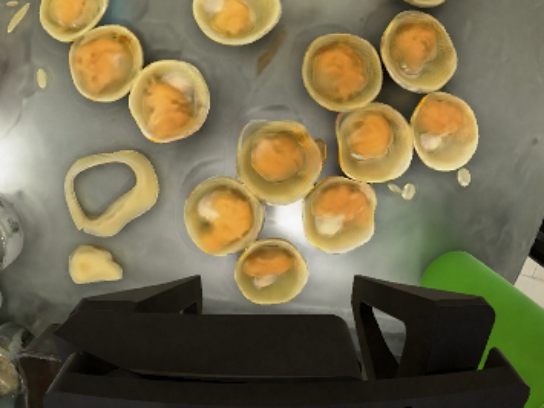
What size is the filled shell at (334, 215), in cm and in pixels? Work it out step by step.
Physical size ≈ 4.9 cm
Endpoints: (302, 215), (373, 215)
Size in the image = 373 - 302 = 71 px
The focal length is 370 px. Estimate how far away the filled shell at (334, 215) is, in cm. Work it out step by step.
Depth = focal length · physical size / size in the image = 370 · 4.9 / 71 = 25.5 cm
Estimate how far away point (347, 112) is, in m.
0.217
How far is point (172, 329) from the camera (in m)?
0.082
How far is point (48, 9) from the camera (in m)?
0.187
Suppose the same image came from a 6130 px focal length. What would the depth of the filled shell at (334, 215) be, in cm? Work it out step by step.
Depth = focal length · physical size / size in the image = 6130 · 4.9 / 71 = 423.1 cm
